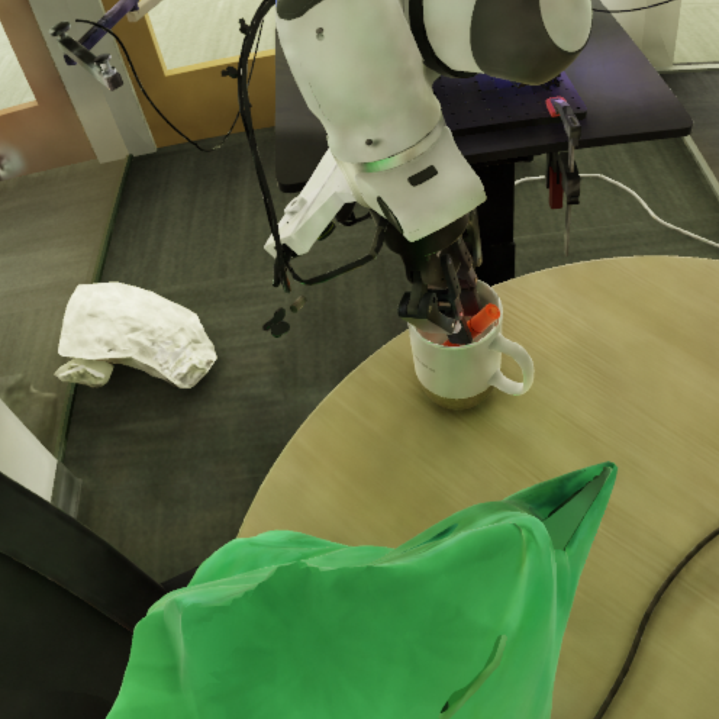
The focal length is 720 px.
Query: Is the green bag at <254, 705> more than 60 centimeters from where the picture was taken? Format: JSON
Result: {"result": false}
Query: Is pixel <242, 261> more than 400 centimeters from where the picture was taken? Format: JSON
Result: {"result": false}
Query: Is pixel <647, 695> more than 100 centimeters from where the picture was taken? Format: JSON
Result: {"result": false}
Query: Is pixel <348, 371> more than 410 centimeters from where the picture was taken? Format: JSON
Result: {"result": false}
Query: Is the white bag at <154, 350> more than 90 centimeters from where the picture was taken? Format: JSON
Result: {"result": true}
